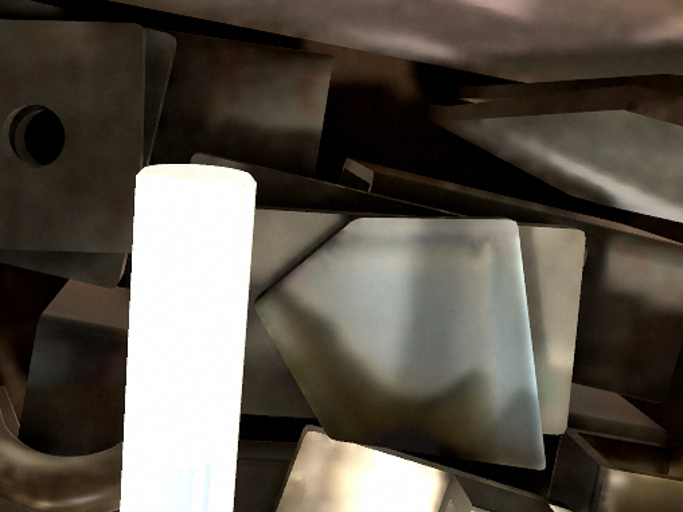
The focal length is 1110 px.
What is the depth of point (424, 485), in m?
0.16
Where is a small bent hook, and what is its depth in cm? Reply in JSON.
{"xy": [57, 487], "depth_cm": 15.8}
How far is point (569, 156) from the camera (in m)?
0.15
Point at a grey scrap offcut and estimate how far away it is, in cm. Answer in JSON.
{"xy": [408, 333], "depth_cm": 15.6}
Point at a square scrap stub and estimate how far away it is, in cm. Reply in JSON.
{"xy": [633, 507], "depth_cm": 15.2}
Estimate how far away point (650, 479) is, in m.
0.15
